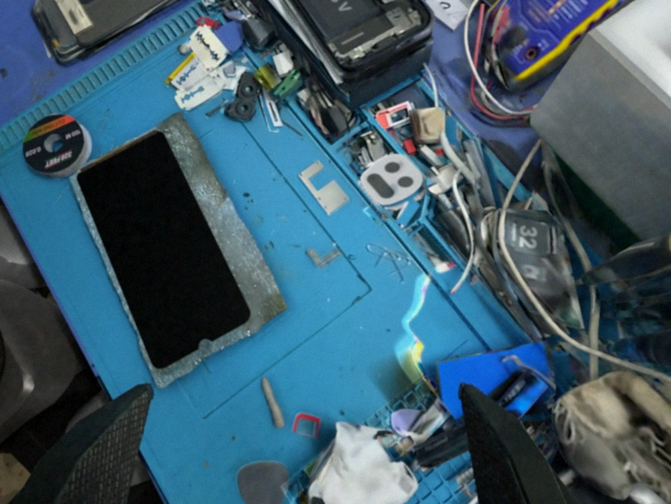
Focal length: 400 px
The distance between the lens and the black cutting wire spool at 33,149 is 0.309 meters.
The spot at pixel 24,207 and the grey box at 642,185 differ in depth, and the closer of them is the grey box at 642,185.
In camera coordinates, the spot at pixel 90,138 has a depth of 0.317 meters.
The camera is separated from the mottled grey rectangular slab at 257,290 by 0.271 meters.
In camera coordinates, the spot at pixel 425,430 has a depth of 0.247 meters.
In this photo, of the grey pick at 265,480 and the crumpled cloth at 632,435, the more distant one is the grey pick.
